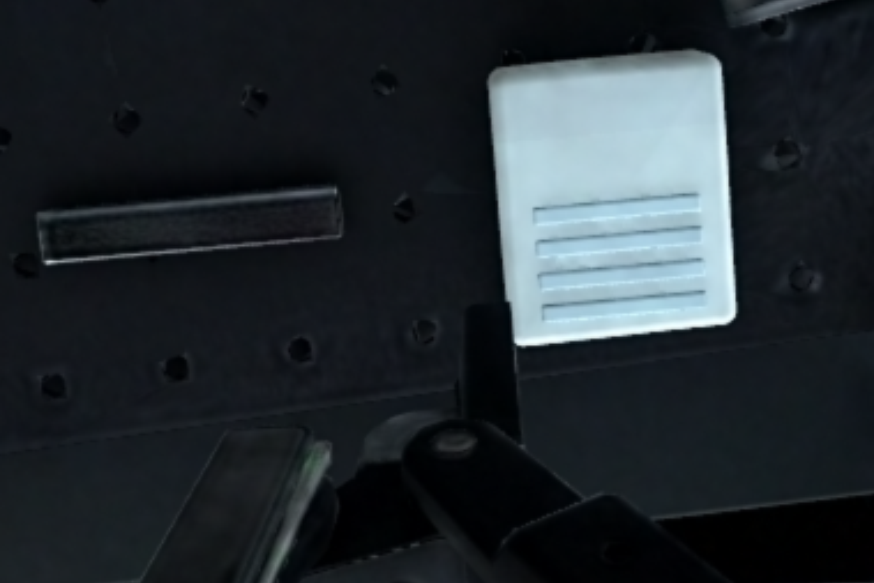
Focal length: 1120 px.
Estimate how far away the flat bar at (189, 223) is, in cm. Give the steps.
Actual size ≈ 5.9 cm
Endpoints: (39, 237), (341, 210)
Size in pixels = √((341 - 39)² + (237 - 210)²) = 303 px
Distance from the camera = focal length × actual size / size in pixels = 1120 × 5.9 / 303 = 21.8 cm
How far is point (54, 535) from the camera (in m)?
0.25
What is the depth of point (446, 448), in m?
0.12
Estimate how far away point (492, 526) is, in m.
0.10
